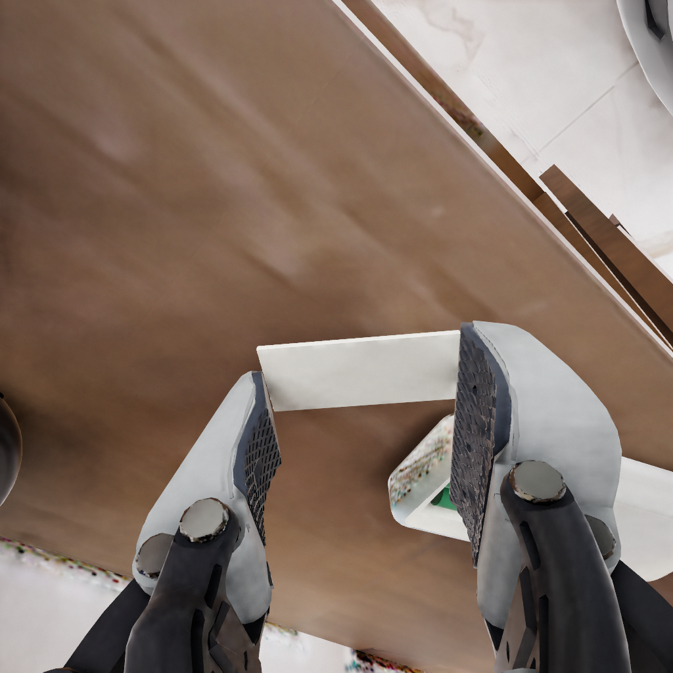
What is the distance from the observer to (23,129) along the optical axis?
0.11 metres

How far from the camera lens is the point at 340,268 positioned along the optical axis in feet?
0.45

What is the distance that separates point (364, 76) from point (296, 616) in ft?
0.96

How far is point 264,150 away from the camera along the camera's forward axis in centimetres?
11.6

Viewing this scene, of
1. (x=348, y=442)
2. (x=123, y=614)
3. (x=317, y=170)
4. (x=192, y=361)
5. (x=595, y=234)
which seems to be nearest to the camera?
(x=123, y=614)

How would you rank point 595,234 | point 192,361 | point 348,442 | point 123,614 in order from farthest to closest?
point 595,234 → point 348,442 → point 192,361 → point 123,614

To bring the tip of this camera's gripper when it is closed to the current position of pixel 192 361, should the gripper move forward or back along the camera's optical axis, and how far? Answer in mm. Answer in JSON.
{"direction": "forward", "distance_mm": 30}

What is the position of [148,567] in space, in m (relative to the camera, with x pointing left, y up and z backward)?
(0.031, -0.039, -0.082)

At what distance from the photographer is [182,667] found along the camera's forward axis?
0.192 ft

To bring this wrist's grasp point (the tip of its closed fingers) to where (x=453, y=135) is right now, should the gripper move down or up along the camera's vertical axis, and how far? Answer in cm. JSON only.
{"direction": "up", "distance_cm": 5.6}

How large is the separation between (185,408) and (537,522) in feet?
0.44

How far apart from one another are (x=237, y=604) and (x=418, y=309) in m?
0.09

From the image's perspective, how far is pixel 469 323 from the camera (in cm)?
10.0

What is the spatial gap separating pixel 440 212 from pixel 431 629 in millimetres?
284

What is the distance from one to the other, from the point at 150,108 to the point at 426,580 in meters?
0.25

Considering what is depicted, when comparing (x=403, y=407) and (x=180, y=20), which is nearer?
(x=180, y=20)

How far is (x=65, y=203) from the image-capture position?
12.5cm

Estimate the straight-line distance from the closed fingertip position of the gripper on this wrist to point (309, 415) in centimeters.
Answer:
5.3

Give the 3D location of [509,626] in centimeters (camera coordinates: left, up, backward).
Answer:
(-2.7, -4.6, -7.7)

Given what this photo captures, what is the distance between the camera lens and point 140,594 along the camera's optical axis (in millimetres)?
85

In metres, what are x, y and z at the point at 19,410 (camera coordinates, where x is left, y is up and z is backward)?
(0.114, -0.026, -0.175)

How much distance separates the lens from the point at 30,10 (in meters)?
0.10

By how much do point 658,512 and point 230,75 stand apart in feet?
0.66

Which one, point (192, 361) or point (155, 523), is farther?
point (192, 361)

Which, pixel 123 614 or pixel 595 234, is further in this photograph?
pixel 595 234

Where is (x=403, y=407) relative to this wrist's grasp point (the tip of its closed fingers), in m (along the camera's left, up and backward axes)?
(-0.018, -0.016, -0.044)

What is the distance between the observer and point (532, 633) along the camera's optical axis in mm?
63
